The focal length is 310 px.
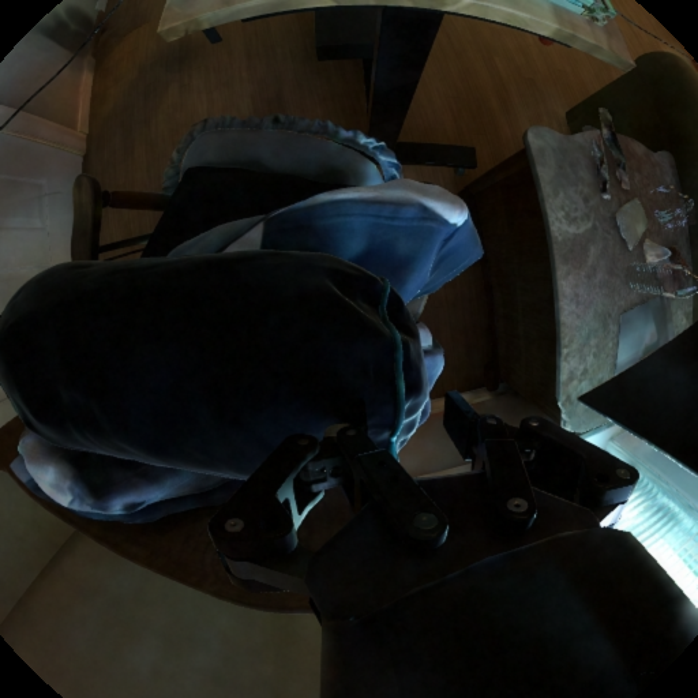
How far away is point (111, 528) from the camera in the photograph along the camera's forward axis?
8.62 inches

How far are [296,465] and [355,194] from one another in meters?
0.239

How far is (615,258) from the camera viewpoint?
1.461 ft

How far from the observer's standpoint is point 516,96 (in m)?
0.806

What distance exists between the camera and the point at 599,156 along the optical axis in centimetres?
37.0

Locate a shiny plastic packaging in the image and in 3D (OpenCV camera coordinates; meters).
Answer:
(619, 156), at (0.538, -0.384, 0.363)

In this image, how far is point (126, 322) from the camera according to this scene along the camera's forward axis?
153 millimetres

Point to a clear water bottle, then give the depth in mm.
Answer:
(686, 284), 295 mm

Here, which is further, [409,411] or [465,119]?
[465,119]

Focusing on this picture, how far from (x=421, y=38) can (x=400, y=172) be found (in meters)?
0.287

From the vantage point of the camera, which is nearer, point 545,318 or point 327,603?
point 327,603

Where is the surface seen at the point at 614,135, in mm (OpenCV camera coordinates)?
(535, -430, 354)

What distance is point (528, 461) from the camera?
11.3 cm

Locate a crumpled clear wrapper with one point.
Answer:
(672,213)

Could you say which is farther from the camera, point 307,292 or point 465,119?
point 465,119

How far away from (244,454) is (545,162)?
0.617 meters

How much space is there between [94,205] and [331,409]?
0.466 metres

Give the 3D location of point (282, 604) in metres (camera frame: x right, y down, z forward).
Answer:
(-0.053, 0.206, 0.187)

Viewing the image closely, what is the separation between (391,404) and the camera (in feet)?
0.536

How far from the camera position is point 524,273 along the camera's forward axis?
681 mm
